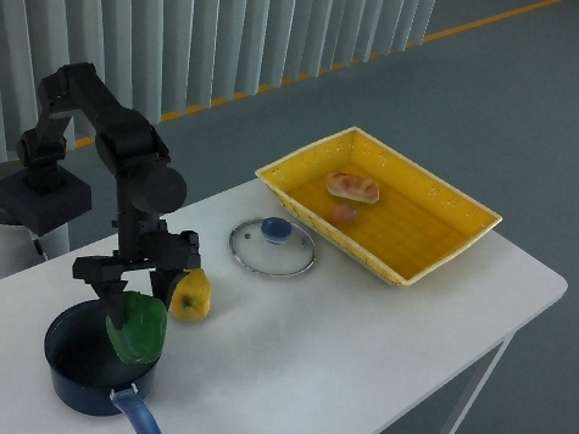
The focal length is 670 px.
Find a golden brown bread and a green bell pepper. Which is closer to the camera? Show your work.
Golden brown bread: at (354, 184), depth ≈ 142.0 cm
Green bell pepper: at (133, 337), depth ≈ 89.6 cm
Depths: 89.6 < 142.0
Closer: green bell pepper
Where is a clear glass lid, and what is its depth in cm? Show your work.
Position in the image: (295, 251)
Edge pixels: (229, 247), (315, 247)
Apparent size = 315 - 229 = 86 px
Actual size ≈ 17.2 cm
Distance from the camera = focal length × actual size / apparent size = 670 × 17.2 / 86 = 134.0 cm
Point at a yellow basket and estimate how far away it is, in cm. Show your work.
Position in the image: (399, 237)
Edge pixels: (289, 153), (455, 256)
Apparent size = √((455 - 289)² + (256 - 153)²) = 195 px
Actual size ≈ 40.9 cm
Distance from the camera = focal length × actual size / apparent size = 670 × 40.9 / 195 = 140.5 cm
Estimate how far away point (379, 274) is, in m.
1.290
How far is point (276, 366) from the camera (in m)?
1.110
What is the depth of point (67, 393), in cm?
97.5
